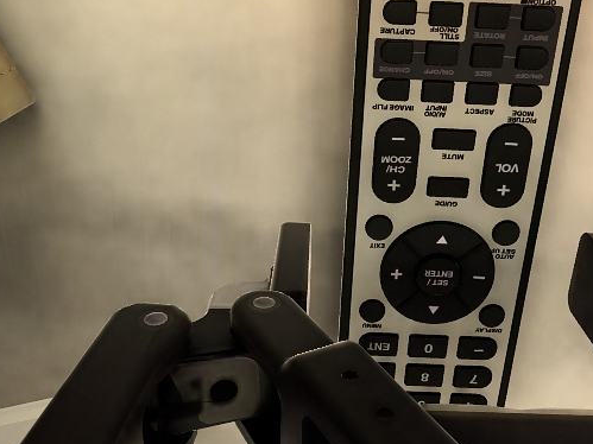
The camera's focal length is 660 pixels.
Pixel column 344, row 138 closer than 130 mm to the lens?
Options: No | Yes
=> No
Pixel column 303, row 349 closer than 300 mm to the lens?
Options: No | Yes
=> Yes
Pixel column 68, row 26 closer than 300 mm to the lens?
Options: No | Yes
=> Yes
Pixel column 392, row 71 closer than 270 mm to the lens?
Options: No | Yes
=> Yes
